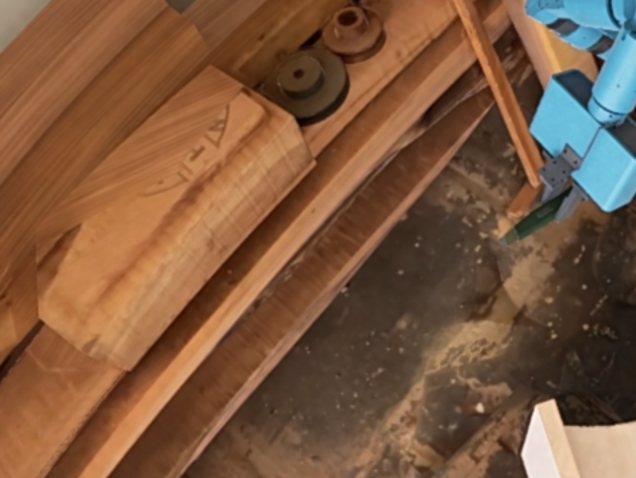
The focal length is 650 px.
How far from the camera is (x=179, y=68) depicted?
136.8 cm

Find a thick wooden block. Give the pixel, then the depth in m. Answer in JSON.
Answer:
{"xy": [166, 191], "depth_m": 1.077}

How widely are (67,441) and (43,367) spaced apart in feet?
0.504

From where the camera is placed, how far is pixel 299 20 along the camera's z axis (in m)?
1.317

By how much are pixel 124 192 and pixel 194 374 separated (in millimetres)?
508

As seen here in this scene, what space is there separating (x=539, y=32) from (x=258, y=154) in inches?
26.08

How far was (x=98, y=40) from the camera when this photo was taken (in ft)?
4.301

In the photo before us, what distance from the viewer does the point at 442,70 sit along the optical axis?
4.247 feet

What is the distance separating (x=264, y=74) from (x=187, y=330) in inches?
20.31

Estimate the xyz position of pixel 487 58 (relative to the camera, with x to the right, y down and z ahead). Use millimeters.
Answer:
(340, -381, 1293)

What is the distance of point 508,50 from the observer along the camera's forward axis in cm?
149.6

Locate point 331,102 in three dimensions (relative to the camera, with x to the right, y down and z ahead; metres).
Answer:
(0.020, -0.251, 1.188)

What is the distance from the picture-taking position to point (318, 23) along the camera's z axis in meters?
1.297

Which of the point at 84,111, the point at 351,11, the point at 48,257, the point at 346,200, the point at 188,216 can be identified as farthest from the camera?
the point at 346,200

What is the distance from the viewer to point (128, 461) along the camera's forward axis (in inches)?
55.16

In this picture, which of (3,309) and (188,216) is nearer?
(188,216)

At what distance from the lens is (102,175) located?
1147mm
